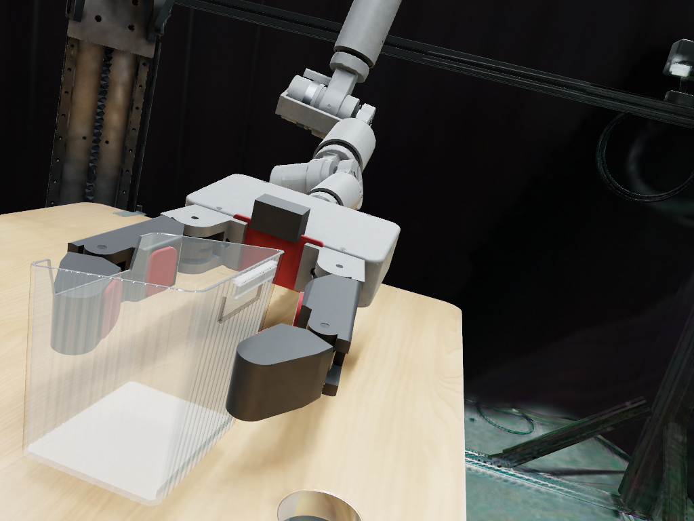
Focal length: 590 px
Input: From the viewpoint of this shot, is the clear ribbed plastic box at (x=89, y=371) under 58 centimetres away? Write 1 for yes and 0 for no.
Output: 1
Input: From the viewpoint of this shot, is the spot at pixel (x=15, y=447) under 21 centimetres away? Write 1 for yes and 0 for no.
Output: 0
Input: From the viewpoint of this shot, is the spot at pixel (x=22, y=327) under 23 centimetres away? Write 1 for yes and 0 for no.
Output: 0
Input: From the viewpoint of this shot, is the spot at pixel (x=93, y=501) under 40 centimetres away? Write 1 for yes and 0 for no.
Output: 1
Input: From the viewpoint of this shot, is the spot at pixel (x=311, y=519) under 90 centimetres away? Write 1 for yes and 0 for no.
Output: 1
